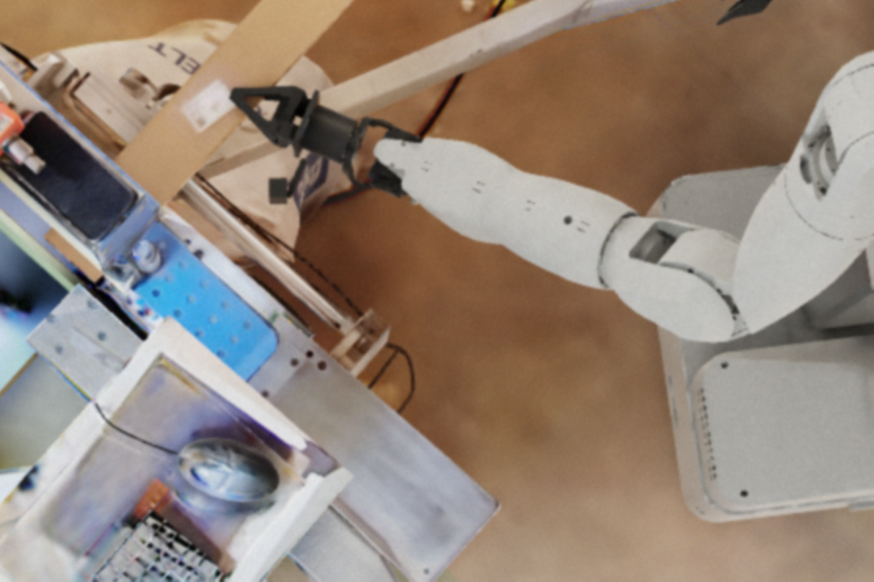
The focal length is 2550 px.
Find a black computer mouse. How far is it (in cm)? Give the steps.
Pixel: (236, 479)
Edge pixels: (178, 453), (277, 486)
Size in pixels = √((277 − 178)² + (486 − 453)²) = 104 px
Actual size ≈ 11.0 cm
Distance from the camera = focal length × actual size / size in pixels = 2550 × 11.0 / 104 = 269.7 cm
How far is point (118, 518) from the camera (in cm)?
270.6
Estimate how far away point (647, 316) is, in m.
2.83
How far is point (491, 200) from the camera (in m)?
2.94
